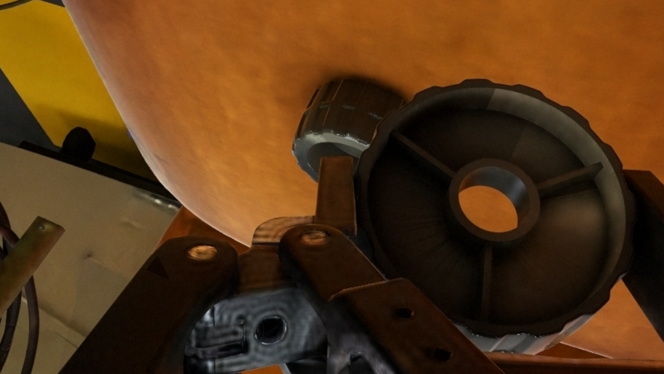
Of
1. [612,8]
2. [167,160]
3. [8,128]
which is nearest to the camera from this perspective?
[612,8]

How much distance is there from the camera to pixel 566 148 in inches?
6.45

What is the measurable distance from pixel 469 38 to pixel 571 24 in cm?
4.0

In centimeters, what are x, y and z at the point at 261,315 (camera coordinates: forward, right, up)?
(11.6, -1.2, -2.1)

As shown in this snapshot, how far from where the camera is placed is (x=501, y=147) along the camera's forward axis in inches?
6.43

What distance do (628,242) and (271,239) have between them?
0.073 m

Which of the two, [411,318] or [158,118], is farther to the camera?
[158,118]

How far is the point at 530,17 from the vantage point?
26.1cm

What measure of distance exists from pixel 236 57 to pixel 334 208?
0.232m

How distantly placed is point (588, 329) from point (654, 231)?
360 mm

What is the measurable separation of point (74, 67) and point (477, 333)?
1441mm

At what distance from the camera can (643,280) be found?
0.479 feet

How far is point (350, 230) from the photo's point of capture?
12.7 centimetres

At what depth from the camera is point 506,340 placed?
14.0cm

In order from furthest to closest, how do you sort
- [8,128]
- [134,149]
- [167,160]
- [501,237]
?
1. [8,128]
2. [134,149]
3. [167,160]
4. [501,237]

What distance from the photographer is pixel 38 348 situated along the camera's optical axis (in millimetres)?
1269

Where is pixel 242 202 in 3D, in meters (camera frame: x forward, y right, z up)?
(0.497, -0.063, -0.011)

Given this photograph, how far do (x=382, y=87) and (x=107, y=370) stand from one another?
0.256 m

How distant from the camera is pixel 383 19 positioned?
28.9 centimetres

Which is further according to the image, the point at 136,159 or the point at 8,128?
the point at 8,128

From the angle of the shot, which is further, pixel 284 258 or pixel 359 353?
pixel 284 258

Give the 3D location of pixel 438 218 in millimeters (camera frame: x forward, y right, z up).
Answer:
(155, 23, -7)

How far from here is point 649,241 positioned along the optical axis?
14.3 cm
